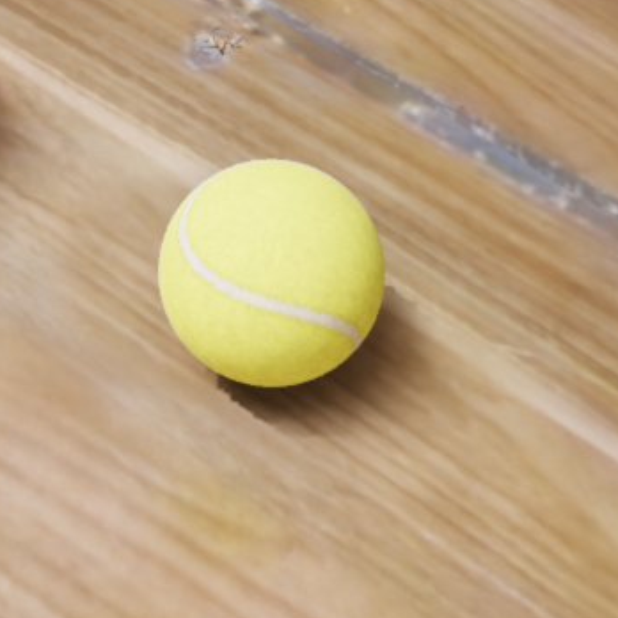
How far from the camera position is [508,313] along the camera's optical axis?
32.0 centimetres

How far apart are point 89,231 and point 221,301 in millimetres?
87

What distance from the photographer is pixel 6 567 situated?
0.828 feet

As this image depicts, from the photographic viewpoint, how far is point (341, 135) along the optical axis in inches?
13.91

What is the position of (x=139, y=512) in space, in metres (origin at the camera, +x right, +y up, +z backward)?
(-0.048, -0.057, -0.265)

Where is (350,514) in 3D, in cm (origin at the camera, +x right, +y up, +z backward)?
(1.2, -6.0, -27.3)

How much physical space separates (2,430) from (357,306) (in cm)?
10.9

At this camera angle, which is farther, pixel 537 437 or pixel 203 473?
pixel 537 437

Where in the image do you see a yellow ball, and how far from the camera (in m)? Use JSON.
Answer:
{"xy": [306, 279], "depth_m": 0.245}

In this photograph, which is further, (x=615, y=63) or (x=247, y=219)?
(x=615, y=63)

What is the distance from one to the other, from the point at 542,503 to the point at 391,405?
0.178 feet

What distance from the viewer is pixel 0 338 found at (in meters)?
0.29

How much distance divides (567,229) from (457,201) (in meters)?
0.04

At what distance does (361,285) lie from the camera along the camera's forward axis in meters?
0.26

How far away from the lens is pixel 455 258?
1.081 feet

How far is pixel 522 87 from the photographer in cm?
38.0

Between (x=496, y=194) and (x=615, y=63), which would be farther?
(x=615, y=63)

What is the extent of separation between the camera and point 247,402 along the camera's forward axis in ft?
0.95
